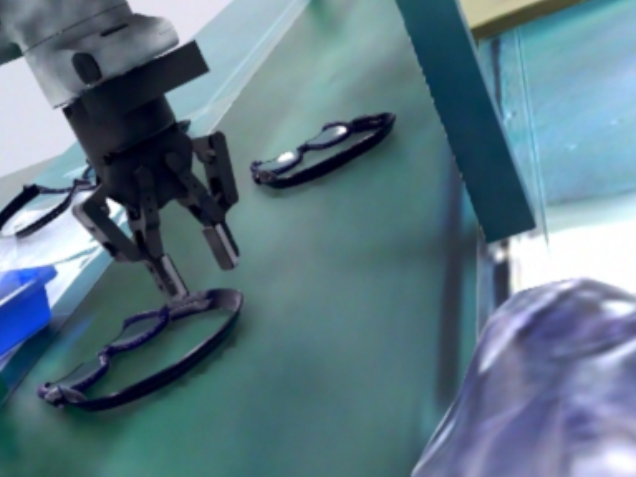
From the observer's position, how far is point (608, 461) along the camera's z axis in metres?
0.38

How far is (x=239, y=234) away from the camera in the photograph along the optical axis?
1120 mm

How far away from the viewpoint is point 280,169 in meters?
1.26

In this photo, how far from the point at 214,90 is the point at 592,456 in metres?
1.65

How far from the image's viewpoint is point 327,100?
1540mm

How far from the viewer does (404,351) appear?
2.396 ft

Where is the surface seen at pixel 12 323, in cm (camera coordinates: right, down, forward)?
(-27.3, 7.6, 105.0)

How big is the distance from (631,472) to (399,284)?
0.47 metres

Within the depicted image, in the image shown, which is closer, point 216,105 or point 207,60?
point 216,105

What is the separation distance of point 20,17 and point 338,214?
33.4cm

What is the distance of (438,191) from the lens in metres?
1.00

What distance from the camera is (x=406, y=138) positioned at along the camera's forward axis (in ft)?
3.95

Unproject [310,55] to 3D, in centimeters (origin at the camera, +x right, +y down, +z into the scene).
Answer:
(-1.2, -29.9, 192.8)

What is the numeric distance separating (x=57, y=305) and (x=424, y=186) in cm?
37.9

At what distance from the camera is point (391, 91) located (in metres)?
1.43

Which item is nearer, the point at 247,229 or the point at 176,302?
the point at 176,302

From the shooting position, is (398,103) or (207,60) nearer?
(398,103)
